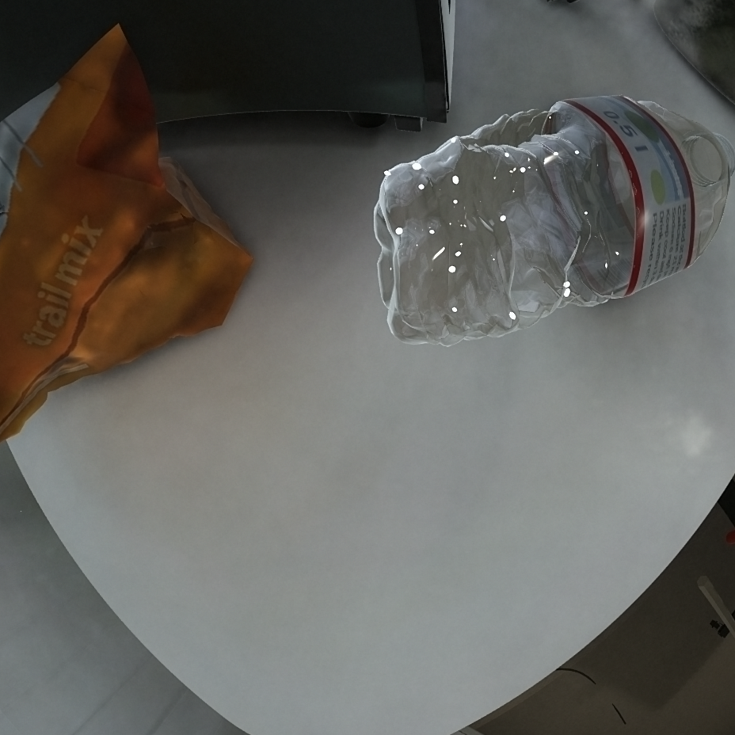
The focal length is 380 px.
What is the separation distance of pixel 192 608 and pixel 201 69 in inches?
8.70

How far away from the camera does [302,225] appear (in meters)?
0.141

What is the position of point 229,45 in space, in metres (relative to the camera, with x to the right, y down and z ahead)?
(-0.042, -0.101, 0.081)

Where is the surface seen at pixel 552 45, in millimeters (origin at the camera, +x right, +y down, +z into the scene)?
(106, -180, 138)

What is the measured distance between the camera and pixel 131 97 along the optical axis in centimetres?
7.3

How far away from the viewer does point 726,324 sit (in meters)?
0.125

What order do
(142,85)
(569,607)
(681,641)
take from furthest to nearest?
(681,641), (569,607), (142,85)

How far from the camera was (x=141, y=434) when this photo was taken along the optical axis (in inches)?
5.57

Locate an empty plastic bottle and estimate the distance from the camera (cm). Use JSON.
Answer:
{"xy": [451, 260], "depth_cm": 8.0}

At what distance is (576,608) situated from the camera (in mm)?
125

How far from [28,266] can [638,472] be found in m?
0.239

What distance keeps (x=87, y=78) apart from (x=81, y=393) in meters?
0.141

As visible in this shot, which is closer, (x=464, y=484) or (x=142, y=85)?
(x=142, y=85)

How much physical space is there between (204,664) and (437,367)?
0.599ft

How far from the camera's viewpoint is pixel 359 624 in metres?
0.131

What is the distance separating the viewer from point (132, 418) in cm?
14.2

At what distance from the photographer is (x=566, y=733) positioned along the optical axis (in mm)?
764

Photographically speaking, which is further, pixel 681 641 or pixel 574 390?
pixel 681 641

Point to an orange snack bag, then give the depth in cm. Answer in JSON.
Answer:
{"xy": [36, 249], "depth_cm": 8.0}
